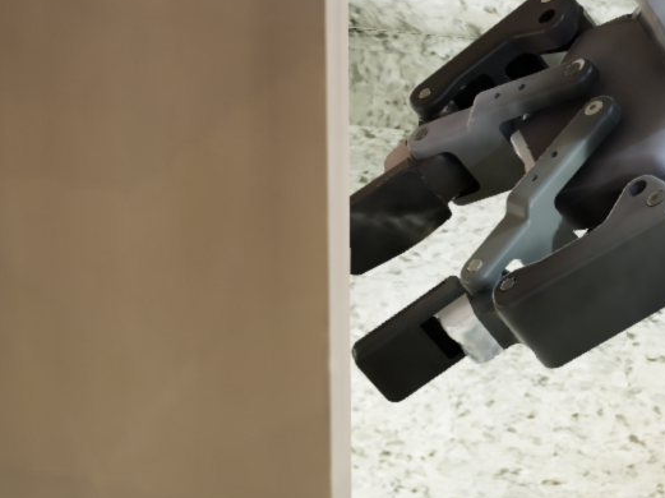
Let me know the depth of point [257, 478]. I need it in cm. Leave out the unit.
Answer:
85
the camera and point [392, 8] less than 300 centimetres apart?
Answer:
yes
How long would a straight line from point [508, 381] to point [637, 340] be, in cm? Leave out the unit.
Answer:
10
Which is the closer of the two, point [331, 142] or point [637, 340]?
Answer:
point [331, 142]
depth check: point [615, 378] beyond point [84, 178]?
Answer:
yes
